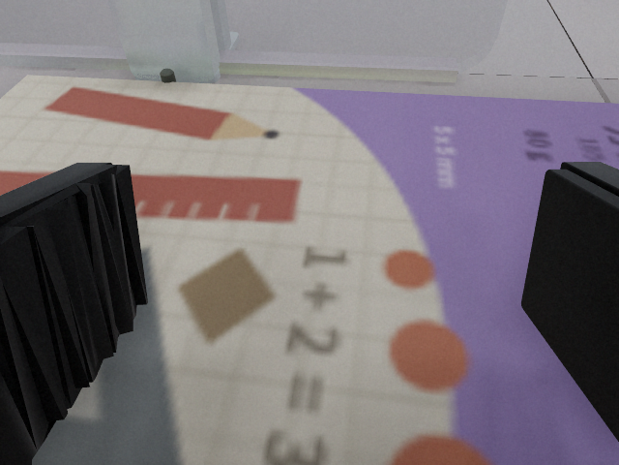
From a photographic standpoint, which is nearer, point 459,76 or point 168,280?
point 168,280

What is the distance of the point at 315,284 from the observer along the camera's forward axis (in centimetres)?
11.1

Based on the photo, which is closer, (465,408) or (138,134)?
(465,408)

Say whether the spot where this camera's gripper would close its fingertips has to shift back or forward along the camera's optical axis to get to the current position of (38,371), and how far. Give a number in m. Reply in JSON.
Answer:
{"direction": "back", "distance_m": 0.027}

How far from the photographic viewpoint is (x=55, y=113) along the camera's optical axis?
0.167 meters

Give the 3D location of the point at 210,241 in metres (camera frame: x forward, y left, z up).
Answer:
(0.121, 0.026, -0.002)

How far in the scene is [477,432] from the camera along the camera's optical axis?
86 millimetres

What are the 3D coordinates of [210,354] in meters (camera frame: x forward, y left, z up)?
(0.099, 0.021, -0.026)

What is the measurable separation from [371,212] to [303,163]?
30mm

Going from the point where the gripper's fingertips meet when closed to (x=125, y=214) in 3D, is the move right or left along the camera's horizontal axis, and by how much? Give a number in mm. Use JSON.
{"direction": "left", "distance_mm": 37}

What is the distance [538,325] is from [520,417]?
2.1 cm

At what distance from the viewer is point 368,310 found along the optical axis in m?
0.105

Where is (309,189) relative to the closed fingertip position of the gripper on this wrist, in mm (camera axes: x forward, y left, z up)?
(50, 4, 14)

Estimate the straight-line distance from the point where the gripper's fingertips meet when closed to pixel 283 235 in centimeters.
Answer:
3.9

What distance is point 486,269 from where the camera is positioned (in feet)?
0.368

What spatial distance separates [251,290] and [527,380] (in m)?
0.063

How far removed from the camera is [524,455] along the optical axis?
0.083 m

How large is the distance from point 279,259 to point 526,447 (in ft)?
0.218

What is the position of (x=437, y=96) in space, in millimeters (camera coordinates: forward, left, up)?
(167, -47, 50)

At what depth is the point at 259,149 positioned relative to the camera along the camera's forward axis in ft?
0.487

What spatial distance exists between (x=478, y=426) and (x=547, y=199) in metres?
0.044

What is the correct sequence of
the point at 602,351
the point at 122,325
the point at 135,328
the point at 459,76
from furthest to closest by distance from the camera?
1. the point at 459,76
2. the point at 135,328
3. the point at 122,325
4. the point at 602,351

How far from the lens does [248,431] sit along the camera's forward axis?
0.286 ft

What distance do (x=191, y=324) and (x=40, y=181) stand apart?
0.047m

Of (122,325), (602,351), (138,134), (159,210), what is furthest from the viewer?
(138,134)

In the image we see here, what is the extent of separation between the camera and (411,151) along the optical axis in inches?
5.72

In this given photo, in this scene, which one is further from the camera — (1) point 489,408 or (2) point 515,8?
(2) point 515,8
